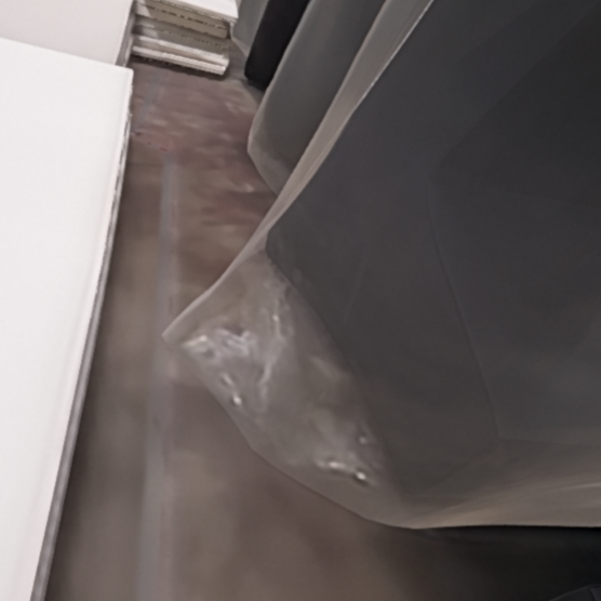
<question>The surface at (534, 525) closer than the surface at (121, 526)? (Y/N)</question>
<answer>N</answer>
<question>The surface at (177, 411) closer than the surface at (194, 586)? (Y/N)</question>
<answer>N</answer>
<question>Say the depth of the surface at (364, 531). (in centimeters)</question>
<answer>approximately 9.3 cm</answer>
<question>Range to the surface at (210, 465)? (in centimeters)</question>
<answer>approximately 8.9 cm</answer>
